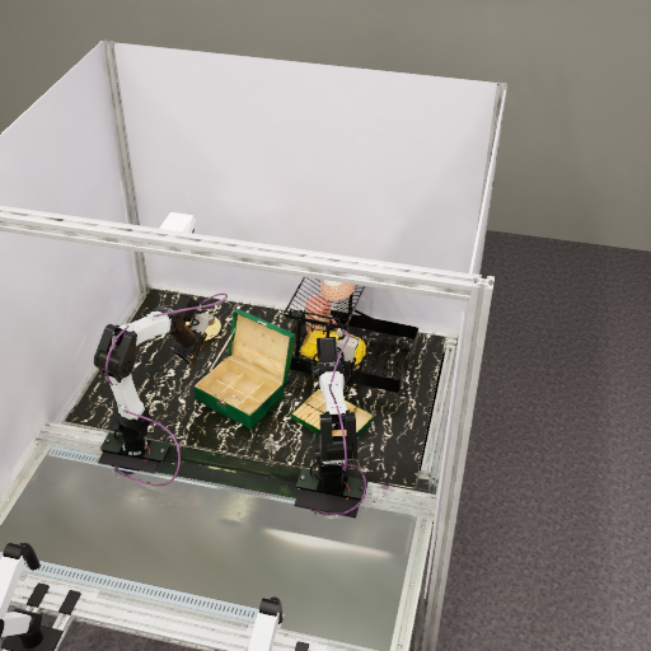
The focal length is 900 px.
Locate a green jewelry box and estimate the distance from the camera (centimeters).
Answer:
[271,350], 286.9 centimeters

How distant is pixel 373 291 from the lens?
3146mm

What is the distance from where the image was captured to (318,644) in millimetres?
2234

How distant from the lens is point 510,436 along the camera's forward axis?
380.4 cm

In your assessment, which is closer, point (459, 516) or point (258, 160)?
point (258, 160)

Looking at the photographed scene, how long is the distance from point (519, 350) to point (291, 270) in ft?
8.619

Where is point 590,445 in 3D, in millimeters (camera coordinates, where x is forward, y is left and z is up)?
(3768, -1113, -504)

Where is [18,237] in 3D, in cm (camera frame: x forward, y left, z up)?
(247.3, 84.6, 24.3)

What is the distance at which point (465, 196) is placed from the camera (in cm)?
282.0

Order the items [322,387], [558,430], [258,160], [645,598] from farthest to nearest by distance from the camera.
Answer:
[558,430]
[645,598]
[258,160]
[322,387]

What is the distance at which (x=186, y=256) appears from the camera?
184.4cm

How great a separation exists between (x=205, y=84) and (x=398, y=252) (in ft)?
2.720

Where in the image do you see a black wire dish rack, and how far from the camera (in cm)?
(363,322), 310.9 cm

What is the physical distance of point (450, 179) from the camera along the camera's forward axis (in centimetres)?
279.6

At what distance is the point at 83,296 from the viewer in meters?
2.923

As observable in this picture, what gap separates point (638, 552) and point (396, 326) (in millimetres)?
1290

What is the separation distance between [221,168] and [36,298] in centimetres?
75.2

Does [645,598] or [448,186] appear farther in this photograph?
[645,598]

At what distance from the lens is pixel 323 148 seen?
2830 mm
